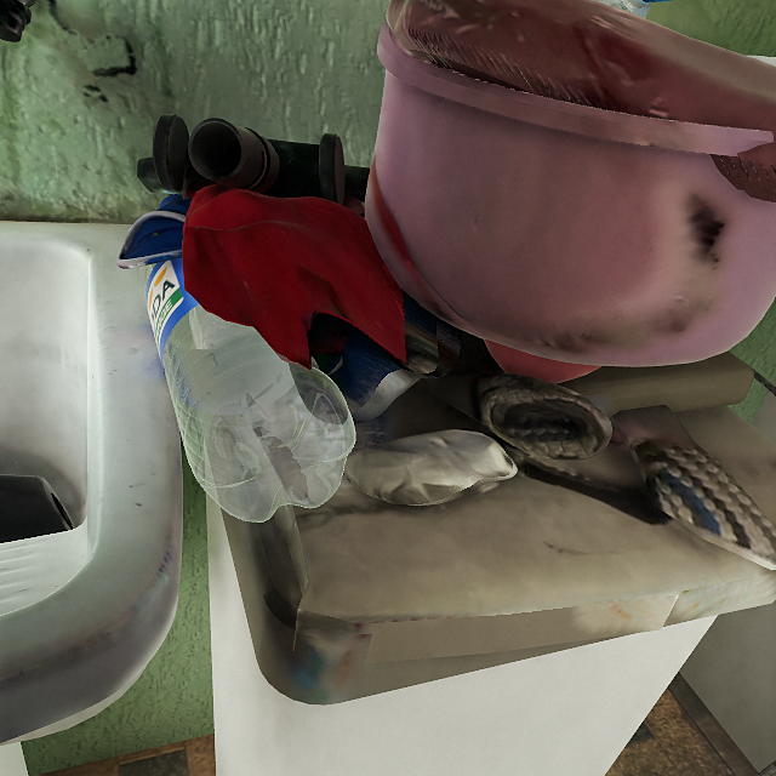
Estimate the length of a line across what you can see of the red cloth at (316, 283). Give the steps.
Physical span ~ 12.5 cm
Edges: (183, 266), (402, 294)
Span in pixels = sqrt((402 - 183)**2 + (294 - 266)**2) = 221 px
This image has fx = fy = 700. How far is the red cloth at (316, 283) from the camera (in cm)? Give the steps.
Depth = focal length * physical span / span in pixels = 700 * 12.5 / 221 = 39.6 cm
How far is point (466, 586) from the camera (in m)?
0.40
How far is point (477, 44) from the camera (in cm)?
29.5
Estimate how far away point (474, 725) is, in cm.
52.5
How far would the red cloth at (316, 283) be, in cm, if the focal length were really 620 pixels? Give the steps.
Depth = focal length * physical span / span in pixels = 620 * 12.5 / 221 = 35.1 cm
